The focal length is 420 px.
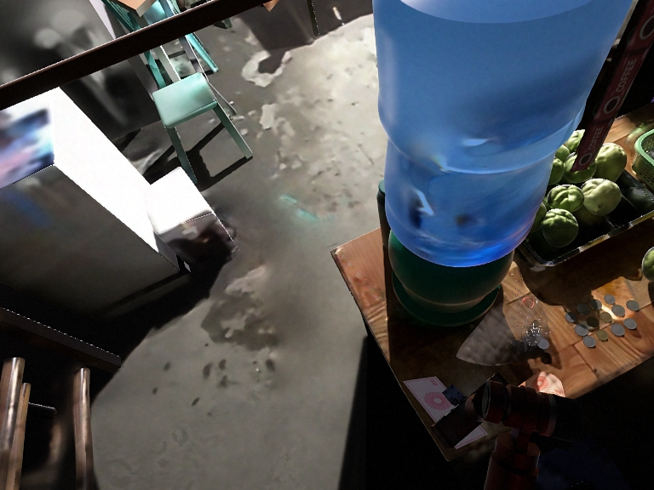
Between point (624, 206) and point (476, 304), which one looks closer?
point (476, 304)

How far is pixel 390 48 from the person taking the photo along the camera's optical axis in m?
0.437

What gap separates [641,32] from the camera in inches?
15.16

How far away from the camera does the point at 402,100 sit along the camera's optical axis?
47.4cm

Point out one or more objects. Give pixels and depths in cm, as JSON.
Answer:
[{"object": "clear plastic bag", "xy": [513, 304], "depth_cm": 93.0}, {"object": "stool", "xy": [184, 109], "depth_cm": 209.2}, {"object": "chayote", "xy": [570, 197], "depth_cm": 95.8}]

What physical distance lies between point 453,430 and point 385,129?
0.513 meters

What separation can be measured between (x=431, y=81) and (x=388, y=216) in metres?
0.341

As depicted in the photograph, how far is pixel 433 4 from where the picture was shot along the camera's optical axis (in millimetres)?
390

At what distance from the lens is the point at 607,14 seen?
14.44 inches

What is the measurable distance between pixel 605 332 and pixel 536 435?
17.91 inches

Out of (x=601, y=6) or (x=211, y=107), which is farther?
(x=211, y=107)

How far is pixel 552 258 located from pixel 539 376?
293 mm

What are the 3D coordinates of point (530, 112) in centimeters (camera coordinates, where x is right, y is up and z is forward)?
(20.8, 13.5, 42.5)

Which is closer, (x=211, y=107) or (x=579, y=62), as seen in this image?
(x=579, y=62)

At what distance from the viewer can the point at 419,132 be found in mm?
489

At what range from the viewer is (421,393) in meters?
0.914

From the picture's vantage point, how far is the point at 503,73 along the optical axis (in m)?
0.384

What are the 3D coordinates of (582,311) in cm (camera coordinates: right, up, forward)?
(57.4, -15.0, 93.5)
